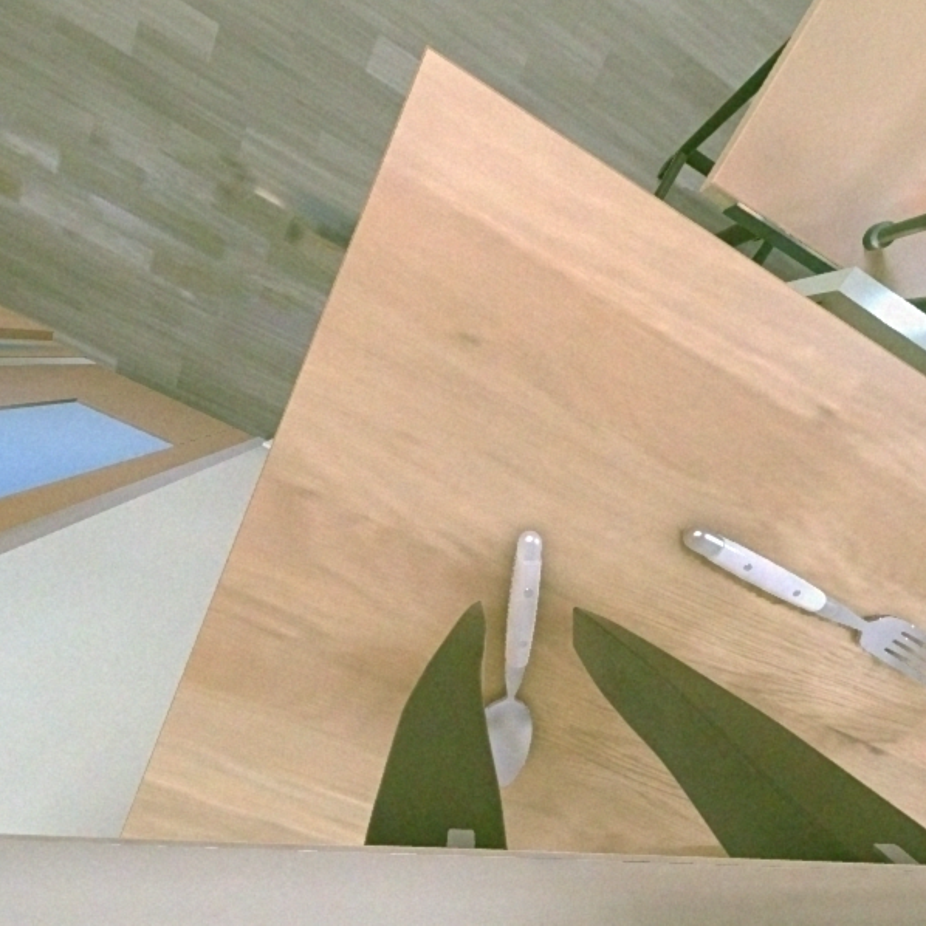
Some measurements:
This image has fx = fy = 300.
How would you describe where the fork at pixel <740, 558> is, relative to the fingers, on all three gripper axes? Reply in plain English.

Relative to the jaws and in their own frame, the fork is 11.6 cm right, 2.3 cm up and 1.7 cm forward.

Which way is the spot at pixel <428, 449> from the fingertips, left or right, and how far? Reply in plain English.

The sideways correction needed to align the end effector with the spot at pixel <428, 449> is 4.7 cm left.

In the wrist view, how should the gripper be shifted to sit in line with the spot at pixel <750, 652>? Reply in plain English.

The end effector points straight at the spot at pixel <750, 652> after shifting 15.0 cm right and 4.2 cm down.

